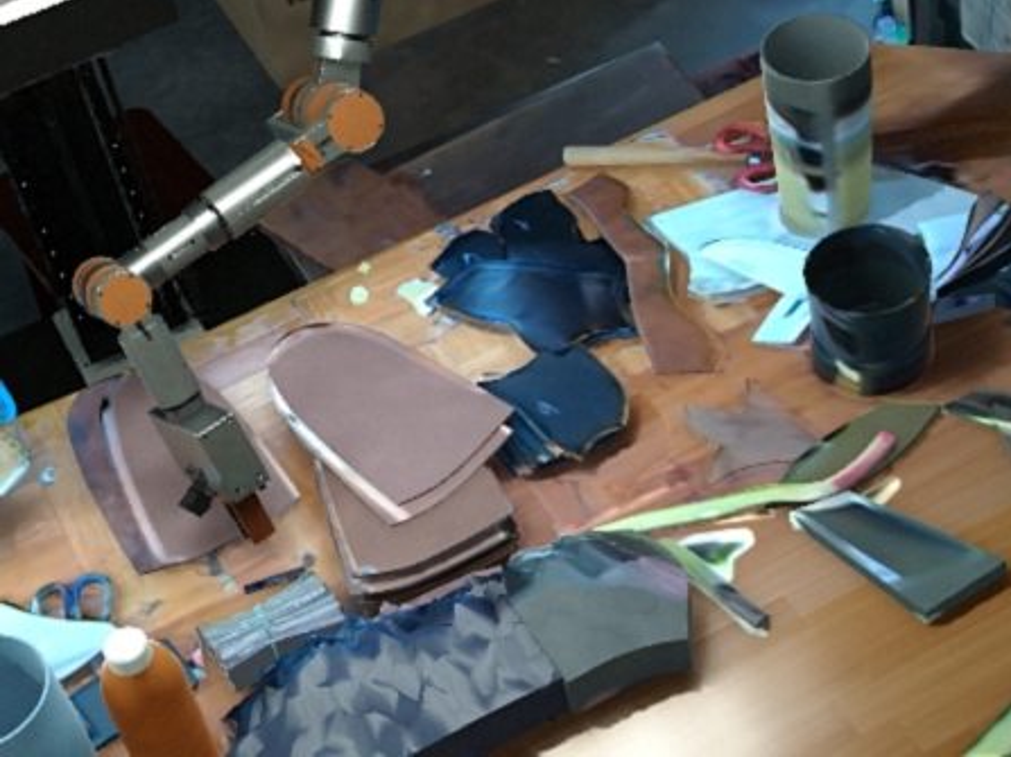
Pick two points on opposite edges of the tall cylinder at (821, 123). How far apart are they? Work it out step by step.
True span ≈ 11.5 cm
Opposite edges: (769, 128), (872, 120)
Apparent span = sqrt((872 - 769)^2 + (128 - 120)^2) = 103 px
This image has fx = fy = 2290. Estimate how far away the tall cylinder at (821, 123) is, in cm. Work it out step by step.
Distance = focal length * true span / apparent span = 2290 * 11.5 / 103 = 255.7 cm
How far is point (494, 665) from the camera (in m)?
2.198
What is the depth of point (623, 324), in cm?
255.3
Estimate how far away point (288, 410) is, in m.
2.460
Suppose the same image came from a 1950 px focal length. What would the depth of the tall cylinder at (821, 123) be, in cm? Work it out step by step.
Distance = focal length * true span / apparent span = 1950 * 11.5 / 103 = 217.7 cm
